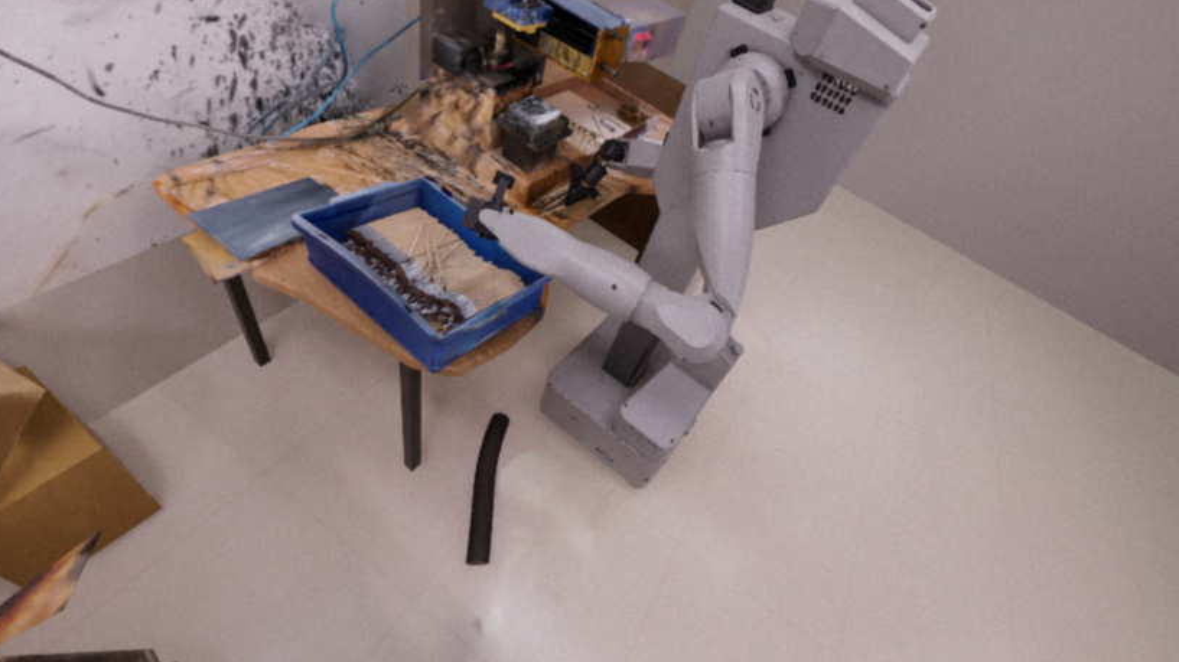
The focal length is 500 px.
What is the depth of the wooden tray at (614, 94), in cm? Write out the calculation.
Physical size ≈ 42.1 cm
Opposite edges: (558, 81), (649, 127)
Size in pixels = √((649 − 558)² + (127 − 81)²) = 102 px
Distance from the camera = focal length × physical size ÷ size in pixels = 500 × 42.1 ÷ 102 = 206.4 cm
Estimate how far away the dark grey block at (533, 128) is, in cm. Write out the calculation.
Physical size ≈ 20.4 cm
Opposite edges: (510, 161), (550, 105)
Size in pixels = √((550 − 510)² + (161 − 105)²) = 69 px
Distance from the camera = focal length × physical size ÷ size in pixels = 500 × 20.4 ÷ 69 = 147.8 cm
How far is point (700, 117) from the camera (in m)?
0.916
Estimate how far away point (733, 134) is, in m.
0.874
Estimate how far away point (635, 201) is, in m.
2.572
